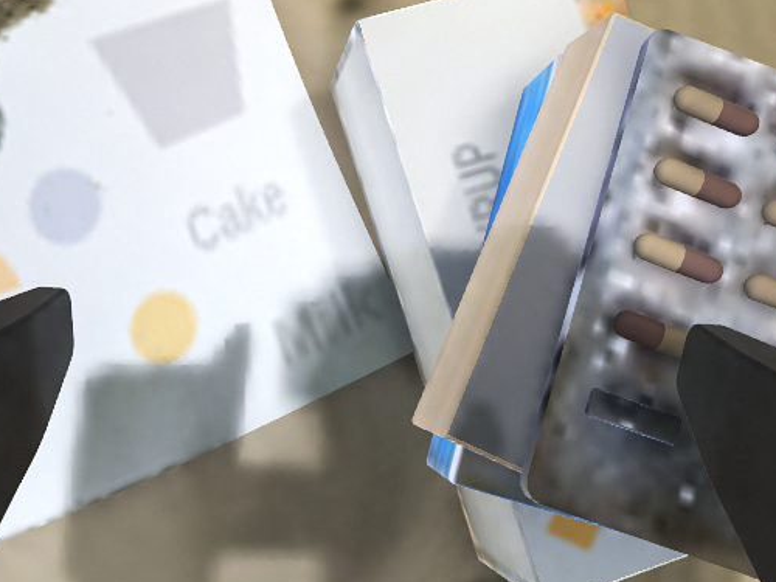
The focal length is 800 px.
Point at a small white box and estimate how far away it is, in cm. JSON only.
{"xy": [528, 284], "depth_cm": 16.1}
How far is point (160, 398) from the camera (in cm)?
24.8
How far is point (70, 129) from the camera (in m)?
0.257
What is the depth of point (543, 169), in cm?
16.8
